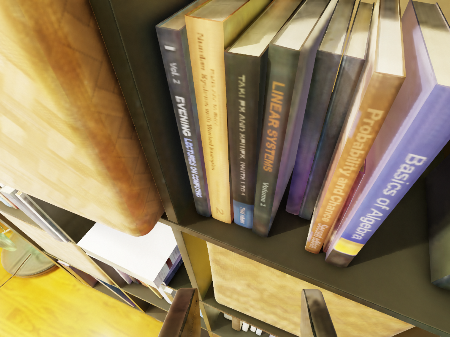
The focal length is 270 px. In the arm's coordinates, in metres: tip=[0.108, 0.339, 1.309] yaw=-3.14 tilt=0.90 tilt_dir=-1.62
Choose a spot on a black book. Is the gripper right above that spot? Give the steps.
Black book: pixel (351, 61)
Where the gripper would land: below the picture
Offset right in the picture ≈ 0.069 m
Offset up in the picture ≈ 0.157 m
Picture right, in the arm's axes = (cos(yaw), sin(yaw)) = (cos(-3.14), sin(-3.14)) = (-1.000, -0.002)
Picture up, in the arm's axes = (-sin(yaw), cos(yaw)) = (0.002, -1.000)
Move = offset right × picture right + offset up × picture up = 0.069 × (-1.000, -0.002) + 0.157 × (0.002, -1.000) = (-0.069, -0.157) m
New position = tip + move = (0.108, 0.339) + (-0.069, -0.157) = (0.039, 0.182) m
Distance to move = √((-0.069)² + (-0.157)²) = 0.171 m
Lined up (within 0.02 m)? 0.171 ≥ 0.02, so no
